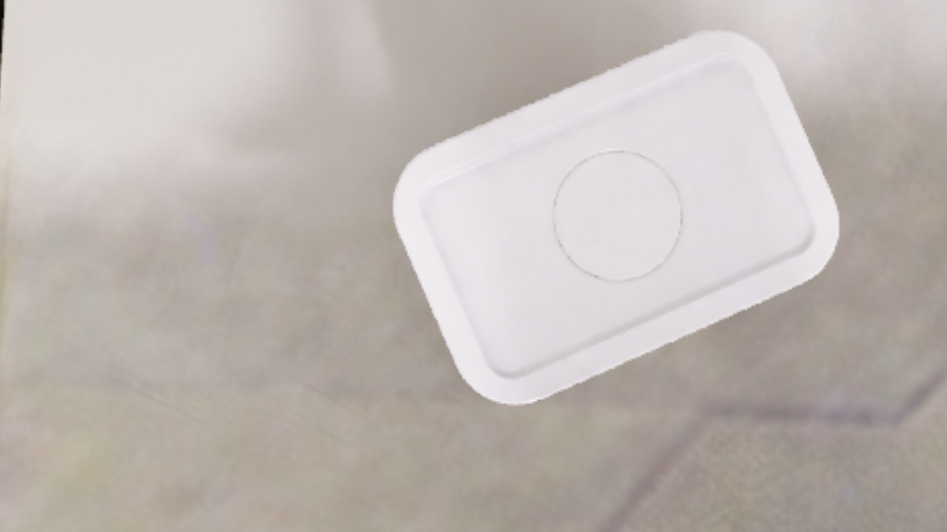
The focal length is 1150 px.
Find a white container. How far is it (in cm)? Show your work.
Position in the image: (587, 190)
Edge pixels: (427, 298), (804, 133)
Apparent size = √((804 - 427)² + (298 - 133)²) = 412 px
Real size ≈ 15.8 cm
Distance = focal length · real size / apparent size = 1150 · 15.8 / 412 = 44.1 cm
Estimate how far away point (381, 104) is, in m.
0.60
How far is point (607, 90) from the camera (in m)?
0.44
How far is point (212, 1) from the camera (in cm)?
59.9
